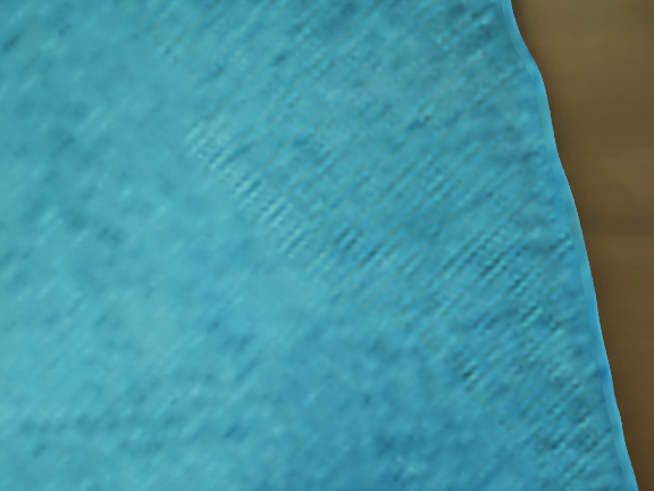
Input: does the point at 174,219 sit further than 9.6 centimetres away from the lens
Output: yep
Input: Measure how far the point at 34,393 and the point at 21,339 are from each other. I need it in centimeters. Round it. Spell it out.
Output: one centimetre
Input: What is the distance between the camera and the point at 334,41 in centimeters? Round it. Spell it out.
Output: seventeen centimetres
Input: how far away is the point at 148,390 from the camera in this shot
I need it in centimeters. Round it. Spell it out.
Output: seventeen centimetres
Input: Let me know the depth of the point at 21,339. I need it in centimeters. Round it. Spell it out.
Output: seventeen centimetres
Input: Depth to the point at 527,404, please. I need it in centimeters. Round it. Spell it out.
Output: seventeen centimetres
